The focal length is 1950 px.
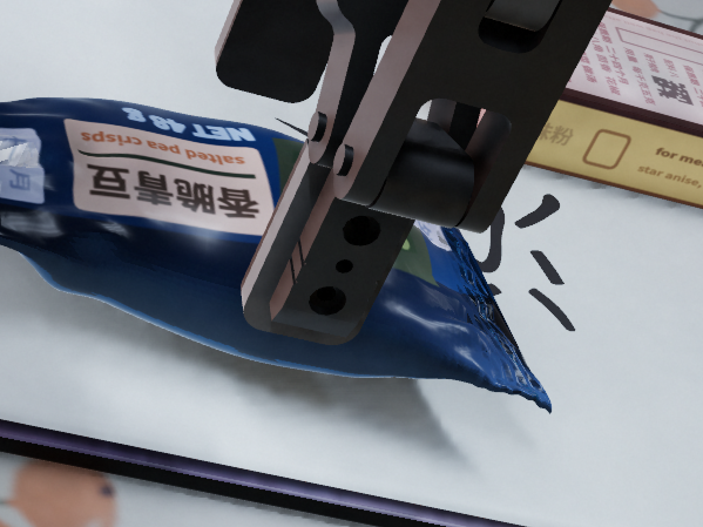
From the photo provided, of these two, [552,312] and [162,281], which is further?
[552,312]

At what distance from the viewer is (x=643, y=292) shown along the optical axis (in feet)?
1.527

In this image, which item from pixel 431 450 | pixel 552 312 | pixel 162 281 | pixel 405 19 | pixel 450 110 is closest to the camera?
pixel 405 19

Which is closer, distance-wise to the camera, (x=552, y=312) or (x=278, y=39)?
(x=278, y=39)

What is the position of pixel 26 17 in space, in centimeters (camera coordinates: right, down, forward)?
(-7.6, -5.8, 45.7)

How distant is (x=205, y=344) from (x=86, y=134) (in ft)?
0.152

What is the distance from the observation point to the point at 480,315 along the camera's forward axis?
15.41 inches

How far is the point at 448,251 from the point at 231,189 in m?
0.050

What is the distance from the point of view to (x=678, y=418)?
0.430 m

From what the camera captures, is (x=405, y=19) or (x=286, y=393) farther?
(x=286, y=393)

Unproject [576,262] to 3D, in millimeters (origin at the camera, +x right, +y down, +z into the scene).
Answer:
(54, 0, 465)

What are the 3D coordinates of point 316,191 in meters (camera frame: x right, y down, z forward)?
(-0.006, -0.012, 0.330)

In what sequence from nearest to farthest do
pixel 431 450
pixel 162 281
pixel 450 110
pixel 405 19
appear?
pixel 405 19, pixel 450 110, pixel 162 281, pixel 431 450

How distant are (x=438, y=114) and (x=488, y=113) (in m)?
0.023

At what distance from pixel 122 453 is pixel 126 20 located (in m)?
0.152

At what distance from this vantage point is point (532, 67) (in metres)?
0.288

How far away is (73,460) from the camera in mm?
350

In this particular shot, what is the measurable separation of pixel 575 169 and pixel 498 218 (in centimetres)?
3.7

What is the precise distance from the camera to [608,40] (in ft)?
1.683

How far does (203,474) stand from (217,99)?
129 millimetres

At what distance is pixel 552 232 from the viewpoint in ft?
1.545

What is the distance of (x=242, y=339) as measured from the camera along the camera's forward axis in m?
0.372

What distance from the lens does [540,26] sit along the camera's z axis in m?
0.285
